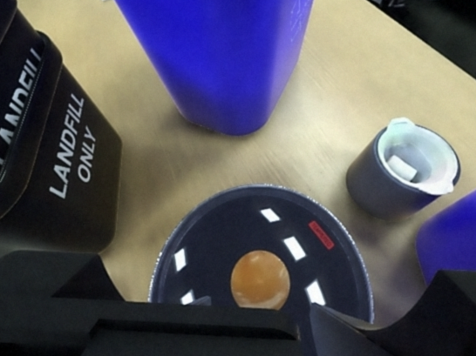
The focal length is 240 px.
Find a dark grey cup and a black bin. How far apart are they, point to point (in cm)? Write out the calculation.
Dark grey cup: pixel (363, 181), depth ≈ 27.0 cm
Black bin: pixel (53, 210), depth ≈ 18.2 cm
Gap in the image plane ≈ 28.0 cm
Depth gap = 27.0 - 18.2 = 8.8 cm
Total distance = √(gap in the image plane² + depth gap²) = √(28.0² + 8.8²) = 29.4 cm
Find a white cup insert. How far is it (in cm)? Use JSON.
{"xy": [425, 148], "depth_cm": 26.3}
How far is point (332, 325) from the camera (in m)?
0.101
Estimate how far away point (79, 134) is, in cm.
23.0
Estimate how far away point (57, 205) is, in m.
0.186
